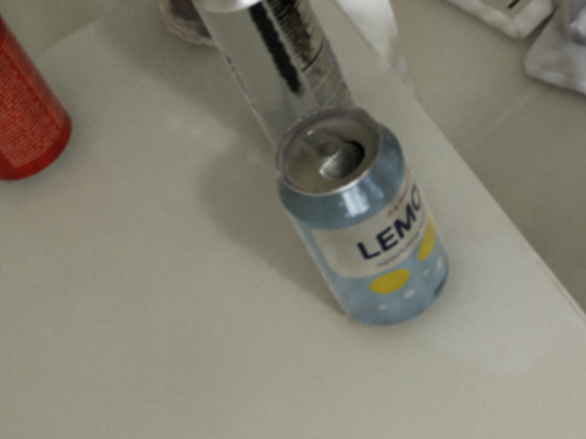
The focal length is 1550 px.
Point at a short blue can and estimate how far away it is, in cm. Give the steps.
Position in the image: (386, 269)
Endpoints: (304, 244), (418, 186)
Size in the image = √((418 - 304)² + (244 - 186)²) = 128 px
Actual size ≈ 6.4 cm
Distance = focal length · actual size / size in the image = 1550 · 6.4 / 128 = 77.5 cm
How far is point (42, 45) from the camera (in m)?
1.361
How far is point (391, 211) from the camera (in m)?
0.759
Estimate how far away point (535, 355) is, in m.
0.797
